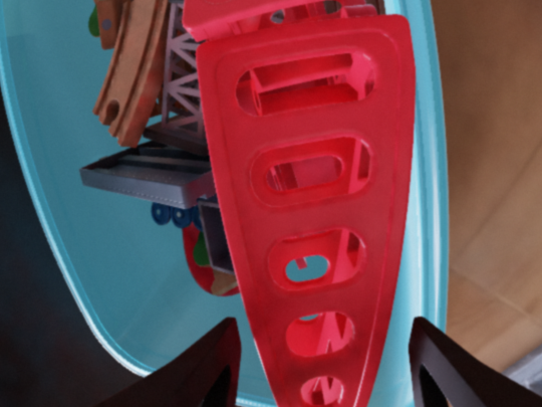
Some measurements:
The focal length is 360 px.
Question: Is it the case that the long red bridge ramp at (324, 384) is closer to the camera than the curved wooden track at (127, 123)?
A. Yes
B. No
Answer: A

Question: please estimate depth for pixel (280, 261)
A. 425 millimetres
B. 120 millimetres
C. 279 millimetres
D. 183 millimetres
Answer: B

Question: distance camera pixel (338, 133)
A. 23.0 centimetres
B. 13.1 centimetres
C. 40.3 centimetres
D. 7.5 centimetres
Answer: D

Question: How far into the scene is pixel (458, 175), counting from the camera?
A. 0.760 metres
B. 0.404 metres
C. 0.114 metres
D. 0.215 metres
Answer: D

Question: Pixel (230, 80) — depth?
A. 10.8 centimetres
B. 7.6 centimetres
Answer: B

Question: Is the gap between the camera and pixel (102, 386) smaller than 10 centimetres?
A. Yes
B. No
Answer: B

